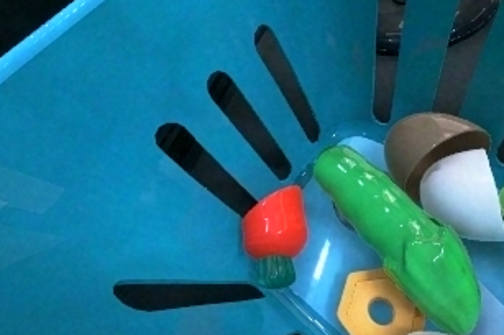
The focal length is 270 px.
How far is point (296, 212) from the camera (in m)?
0.13
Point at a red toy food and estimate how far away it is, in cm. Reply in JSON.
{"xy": [283, 217], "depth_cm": 12.5}
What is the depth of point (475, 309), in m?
0.09
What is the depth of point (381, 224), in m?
0.10
